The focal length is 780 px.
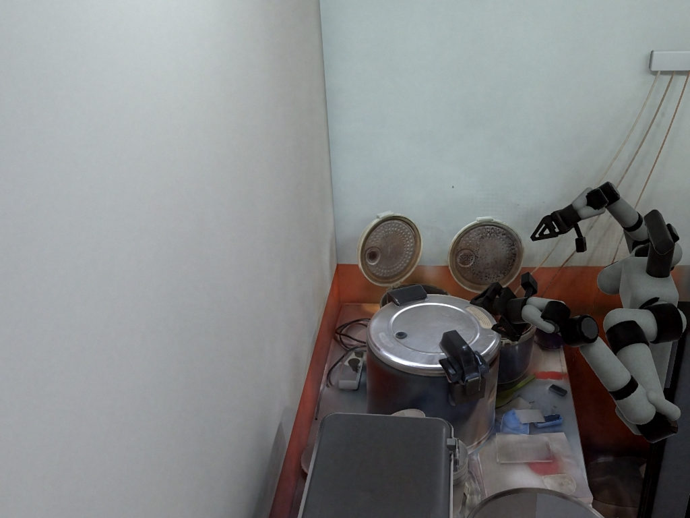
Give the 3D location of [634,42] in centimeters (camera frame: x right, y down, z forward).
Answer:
(88.3, -65.9, 236.9)

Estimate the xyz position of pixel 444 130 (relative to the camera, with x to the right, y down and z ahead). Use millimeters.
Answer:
(331, -428, 2589)

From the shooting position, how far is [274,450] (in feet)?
6.215

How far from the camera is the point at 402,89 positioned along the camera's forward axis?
2.537 m

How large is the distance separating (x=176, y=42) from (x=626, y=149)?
1795 mm

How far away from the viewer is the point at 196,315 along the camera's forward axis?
1.298m

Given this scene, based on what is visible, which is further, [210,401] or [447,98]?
[447,98]

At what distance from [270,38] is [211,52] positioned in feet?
1.519

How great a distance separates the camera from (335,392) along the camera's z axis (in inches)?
99.29

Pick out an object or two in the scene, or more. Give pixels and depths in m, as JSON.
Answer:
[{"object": "power strip", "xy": [356, 361], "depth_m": 2.600}, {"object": "flat rectangular sheet", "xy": [508, 453], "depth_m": 2.201}]

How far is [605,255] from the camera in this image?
273.8cm

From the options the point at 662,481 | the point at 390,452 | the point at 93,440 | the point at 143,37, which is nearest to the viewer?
the point at 93,440

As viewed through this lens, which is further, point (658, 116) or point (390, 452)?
point (658, 116)

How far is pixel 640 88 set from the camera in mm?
2435

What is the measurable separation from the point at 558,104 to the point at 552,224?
49.0cm

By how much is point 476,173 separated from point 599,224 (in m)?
0.465

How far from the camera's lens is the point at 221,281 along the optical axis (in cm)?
143.6

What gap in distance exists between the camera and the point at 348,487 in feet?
5.504
